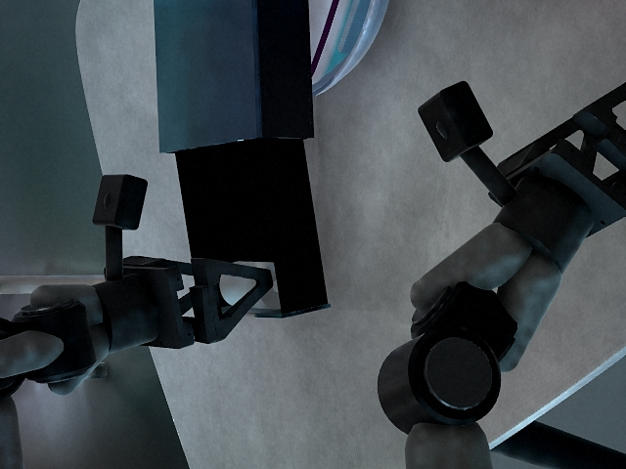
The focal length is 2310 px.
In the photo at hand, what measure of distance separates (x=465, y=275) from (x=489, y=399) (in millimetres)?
90

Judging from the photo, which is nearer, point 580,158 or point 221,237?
point 580,158

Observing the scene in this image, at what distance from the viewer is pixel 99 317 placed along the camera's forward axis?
1820 millimetres

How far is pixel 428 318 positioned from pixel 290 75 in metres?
0.411

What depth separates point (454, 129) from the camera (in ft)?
4.924

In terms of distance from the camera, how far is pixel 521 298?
1.495 m

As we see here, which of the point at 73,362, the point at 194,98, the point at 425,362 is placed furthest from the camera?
the point at 194,98

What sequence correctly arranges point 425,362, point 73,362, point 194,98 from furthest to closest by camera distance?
point 194,98, point 73,362, point 425,362

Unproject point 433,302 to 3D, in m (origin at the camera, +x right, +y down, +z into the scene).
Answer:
(0.078, 0.044, 1.496)

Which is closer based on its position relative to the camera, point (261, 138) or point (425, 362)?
point (425, 362)

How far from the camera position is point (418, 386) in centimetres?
143.4

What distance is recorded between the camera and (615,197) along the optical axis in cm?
148.9

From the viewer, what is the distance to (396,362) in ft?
4.791

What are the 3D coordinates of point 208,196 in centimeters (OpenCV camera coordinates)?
(-8.9, -3.2, 197.5)

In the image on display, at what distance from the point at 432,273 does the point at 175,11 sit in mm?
517

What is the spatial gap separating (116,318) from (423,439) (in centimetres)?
44.1

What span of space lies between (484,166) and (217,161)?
503mm

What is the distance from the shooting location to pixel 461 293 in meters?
1.488

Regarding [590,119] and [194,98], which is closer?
[590,119]

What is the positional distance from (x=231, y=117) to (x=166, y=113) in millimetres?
102

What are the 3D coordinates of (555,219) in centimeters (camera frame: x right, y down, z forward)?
(15.6, -1.0, 149.5)

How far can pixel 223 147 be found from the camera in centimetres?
196.4

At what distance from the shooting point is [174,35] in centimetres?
193.5
